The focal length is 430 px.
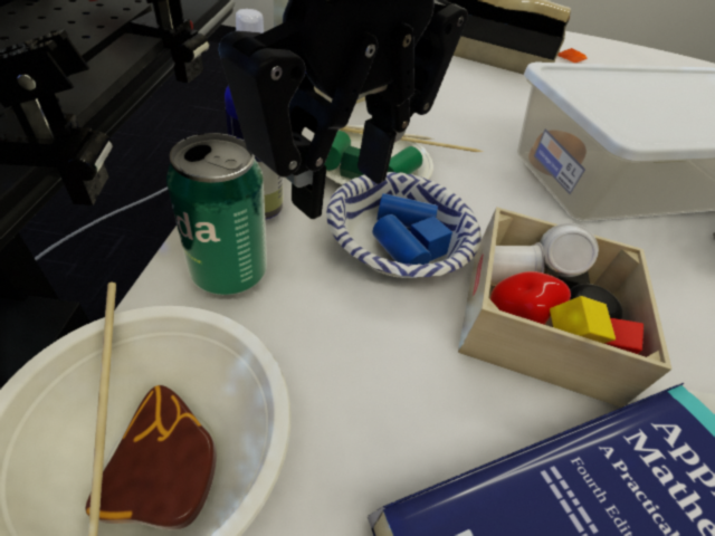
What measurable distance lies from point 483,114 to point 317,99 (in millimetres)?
526

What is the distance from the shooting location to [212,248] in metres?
0.311

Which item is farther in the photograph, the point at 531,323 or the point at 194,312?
the point at 531,323

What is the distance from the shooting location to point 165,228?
1435 mm

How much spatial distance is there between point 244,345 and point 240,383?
30mm

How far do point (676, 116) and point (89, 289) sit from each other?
4.511 feet

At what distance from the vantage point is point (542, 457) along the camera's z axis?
254 millimetres

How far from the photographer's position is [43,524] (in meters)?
0.217

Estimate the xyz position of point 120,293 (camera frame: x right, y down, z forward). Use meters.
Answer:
(-0.687, 0.073, 1.235)

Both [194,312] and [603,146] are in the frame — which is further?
[603,146]

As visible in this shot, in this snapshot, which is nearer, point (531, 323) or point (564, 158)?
point (531, 323)

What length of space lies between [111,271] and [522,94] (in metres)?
1.203

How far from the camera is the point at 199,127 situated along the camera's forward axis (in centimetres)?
188.0

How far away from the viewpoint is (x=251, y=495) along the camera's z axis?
209mm

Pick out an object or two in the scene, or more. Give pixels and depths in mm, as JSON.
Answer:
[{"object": "skewer", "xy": [99, 459], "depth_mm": 208}, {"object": "toy steak", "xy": [153, 453], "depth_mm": 248}, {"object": "blue block", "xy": [428, 236], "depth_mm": 398}, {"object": "green soda can", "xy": [237, 262], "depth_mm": 328}, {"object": "plastic container", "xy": [579, 155], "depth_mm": 462}, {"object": "yellow block", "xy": [564, 317], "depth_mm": 318}]

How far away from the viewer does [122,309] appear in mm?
341

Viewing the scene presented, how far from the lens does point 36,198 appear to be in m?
0.255

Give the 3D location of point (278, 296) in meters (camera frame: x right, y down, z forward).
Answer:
(-0.068, 0.025, 0.370)
